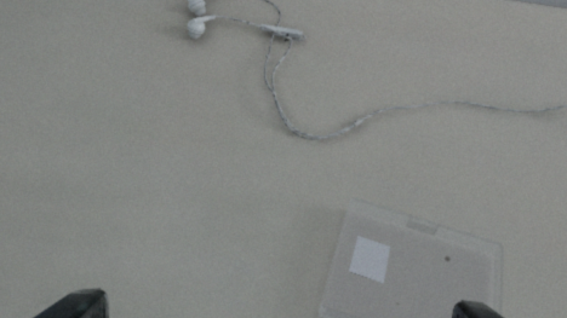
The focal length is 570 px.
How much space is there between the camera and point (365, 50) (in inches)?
21.42

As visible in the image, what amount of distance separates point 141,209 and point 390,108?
226 mm

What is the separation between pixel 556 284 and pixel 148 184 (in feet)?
0.961

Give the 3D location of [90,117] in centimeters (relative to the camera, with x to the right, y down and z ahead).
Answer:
(-14.8, -3.2, 43.7)

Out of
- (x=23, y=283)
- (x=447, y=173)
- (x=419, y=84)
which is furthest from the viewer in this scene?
(x=419, y=84)

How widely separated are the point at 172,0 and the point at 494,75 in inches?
12.71

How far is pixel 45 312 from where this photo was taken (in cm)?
10.4

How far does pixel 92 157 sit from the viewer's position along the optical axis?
411 mm

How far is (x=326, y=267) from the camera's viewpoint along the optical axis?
37.4 centimetres

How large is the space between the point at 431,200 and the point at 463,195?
2.8 cm

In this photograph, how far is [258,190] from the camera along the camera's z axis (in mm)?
411

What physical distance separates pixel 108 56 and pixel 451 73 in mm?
315

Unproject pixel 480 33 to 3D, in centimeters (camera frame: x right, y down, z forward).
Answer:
(20.7, -13.3, 59.2)

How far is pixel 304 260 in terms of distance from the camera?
376mm

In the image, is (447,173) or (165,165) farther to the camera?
(447,173)

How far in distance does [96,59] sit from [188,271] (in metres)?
0.222

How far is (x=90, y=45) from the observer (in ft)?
1.623

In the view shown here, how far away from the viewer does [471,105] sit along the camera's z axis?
50.9 cm

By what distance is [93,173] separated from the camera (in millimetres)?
401

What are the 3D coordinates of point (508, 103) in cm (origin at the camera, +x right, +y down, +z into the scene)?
(20.7, -5.1, 51.8)

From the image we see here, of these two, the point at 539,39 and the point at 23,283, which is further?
the point at 539,39

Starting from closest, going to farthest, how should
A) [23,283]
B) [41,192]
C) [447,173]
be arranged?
[23,283] < [41,192] < [447,173]
